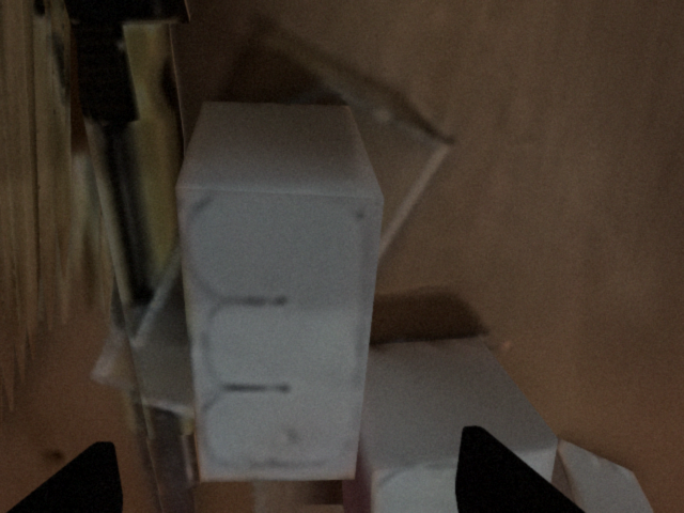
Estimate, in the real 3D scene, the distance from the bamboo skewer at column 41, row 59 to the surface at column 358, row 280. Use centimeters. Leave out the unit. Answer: 9.5
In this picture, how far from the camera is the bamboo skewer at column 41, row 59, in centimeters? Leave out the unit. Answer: 16.4
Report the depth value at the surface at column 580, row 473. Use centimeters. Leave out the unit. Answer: 22.5
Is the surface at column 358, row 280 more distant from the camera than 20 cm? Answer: No
